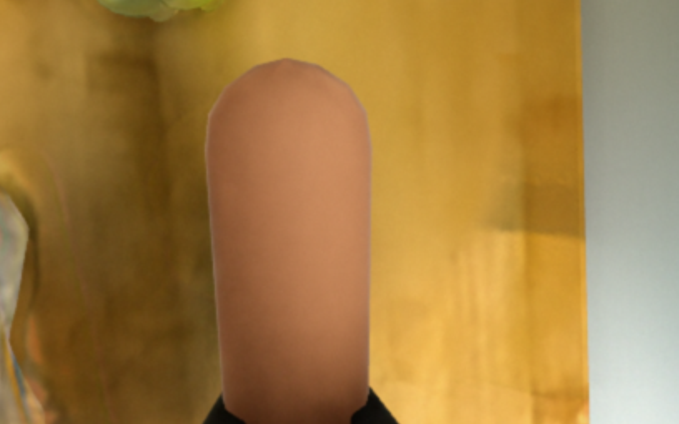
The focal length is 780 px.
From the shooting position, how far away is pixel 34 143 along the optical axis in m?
0.24

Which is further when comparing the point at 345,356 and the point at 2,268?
the point at 2,268

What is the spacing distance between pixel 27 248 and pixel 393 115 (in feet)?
0.40

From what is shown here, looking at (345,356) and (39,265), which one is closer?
(345,356)

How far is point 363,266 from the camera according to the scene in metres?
0.09

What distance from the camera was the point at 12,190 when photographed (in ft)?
0.80

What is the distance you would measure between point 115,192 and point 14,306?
0.05m

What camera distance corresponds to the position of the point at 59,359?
24.9 cm

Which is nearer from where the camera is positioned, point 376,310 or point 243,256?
point 243,256

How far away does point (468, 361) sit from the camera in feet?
0.83

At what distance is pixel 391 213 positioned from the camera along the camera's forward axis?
248 millimetres

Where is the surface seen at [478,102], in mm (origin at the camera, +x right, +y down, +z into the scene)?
(43, -34, 246)

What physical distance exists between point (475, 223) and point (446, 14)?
0.214 ft

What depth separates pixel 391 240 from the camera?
24.9 cm

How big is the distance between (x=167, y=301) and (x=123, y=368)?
2.6cm

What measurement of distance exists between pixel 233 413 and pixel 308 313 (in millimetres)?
18

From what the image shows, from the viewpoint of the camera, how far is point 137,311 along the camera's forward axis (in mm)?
249

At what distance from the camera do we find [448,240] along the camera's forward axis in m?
0.25

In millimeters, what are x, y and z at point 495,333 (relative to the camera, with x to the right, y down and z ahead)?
(50, 39, 252)

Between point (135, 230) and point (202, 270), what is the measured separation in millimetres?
24

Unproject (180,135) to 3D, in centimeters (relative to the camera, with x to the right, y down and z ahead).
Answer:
(-4.9, -2.4, 24.5)
